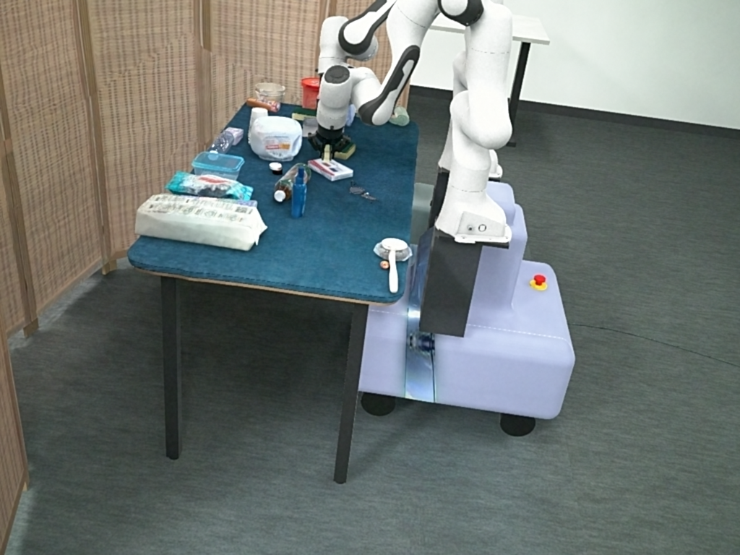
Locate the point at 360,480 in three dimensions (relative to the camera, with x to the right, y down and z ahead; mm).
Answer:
(-30, 629, 2383)

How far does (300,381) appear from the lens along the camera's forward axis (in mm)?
2776

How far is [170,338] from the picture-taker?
7.014 feet

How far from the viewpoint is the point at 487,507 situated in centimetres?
234.1

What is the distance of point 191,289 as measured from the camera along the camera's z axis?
127.24 inches

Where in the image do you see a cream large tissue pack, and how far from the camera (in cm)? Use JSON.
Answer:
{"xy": [218, 230], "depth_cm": 198.2}

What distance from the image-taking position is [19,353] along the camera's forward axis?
2.74 meters

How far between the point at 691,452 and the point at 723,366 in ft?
2.12

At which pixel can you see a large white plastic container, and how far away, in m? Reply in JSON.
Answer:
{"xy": [273, 139], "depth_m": 2.503}

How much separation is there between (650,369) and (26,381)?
234.8 centimetres

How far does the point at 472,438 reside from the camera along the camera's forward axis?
2.61 meters

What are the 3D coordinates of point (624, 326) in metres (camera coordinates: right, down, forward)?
(1.112, 0.213, 3.358)

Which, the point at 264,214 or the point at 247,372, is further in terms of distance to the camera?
the point at 247,372

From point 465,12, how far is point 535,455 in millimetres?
1457

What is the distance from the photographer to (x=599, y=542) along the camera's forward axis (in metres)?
2.27

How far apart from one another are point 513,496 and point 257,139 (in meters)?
1.40

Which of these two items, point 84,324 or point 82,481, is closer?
point 82,481

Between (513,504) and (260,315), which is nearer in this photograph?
(513,504)

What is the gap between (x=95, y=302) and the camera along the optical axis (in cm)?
306.9
